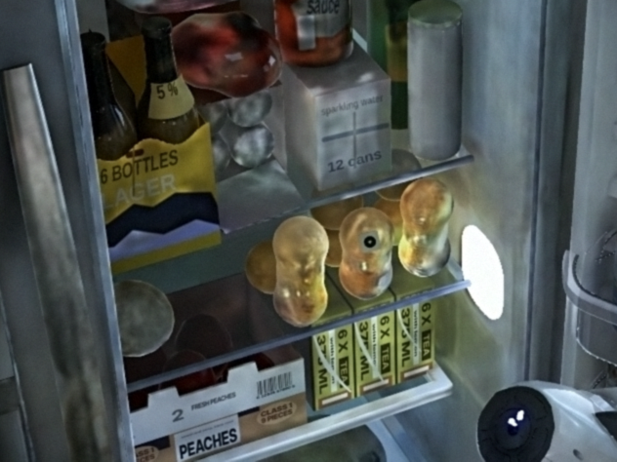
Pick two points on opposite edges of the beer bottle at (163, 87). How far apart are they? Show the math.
Physical size ~ 12.0 cm
Edge pixels: (155, 16), (171, 144)
Apparent size = sqrt((171 - 155)**2 + (144 - 16)**2) = 129 px
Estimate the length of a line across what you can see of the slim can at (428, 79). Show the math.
Physical size ~ 5.5 cm
Edge pixels: (408, 79), (462, 79)
Apparent size = 462 - 408 = 54 px
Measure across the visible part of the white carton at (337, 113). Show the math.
Physical size ~ 12.2 cm
Edge pixels: (332, 65), (345, 183)
Apparent size = sqrt((345 - 332)**2 + (183 - 65)**2) = 119 px
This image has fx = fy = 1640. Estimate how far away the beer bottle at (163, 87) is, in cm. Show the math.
Distance = focal length * physical size / apparent size = 1640 * 12.0 / 129 = 152.6 cm
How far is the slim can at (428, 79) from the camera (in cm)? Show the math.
Distance = focal length * physical size / apparent size = 1640 * 5.5 / 54 = 167.0 cm
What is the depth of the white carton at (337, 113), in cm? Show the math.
Distance = focal length * physical size / apparent size = 1640 * 12.2 / 119 = 168.1 cm
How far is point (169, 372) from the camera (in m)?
1.692
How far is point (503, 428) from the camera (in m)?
1.234
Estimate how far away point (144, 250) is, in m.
1.555
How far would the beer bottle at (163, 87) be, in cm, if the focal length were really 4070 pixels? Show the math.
Distance = focal length * physical size / apparent size = 4070 * 12.0 / 129 = 378.6 cm
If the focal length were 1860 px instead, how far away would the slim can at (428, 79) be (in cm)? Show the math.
Distance = focal length * physical size / apparent size = 1860 * 5.5 / 54 = 189.4 cm
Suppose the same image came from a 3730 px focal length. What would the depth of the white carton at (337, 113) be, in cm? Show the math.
Distance = focal length * physical size / apparent size = 3730 * 12.2 / 119 = 382.4 cm
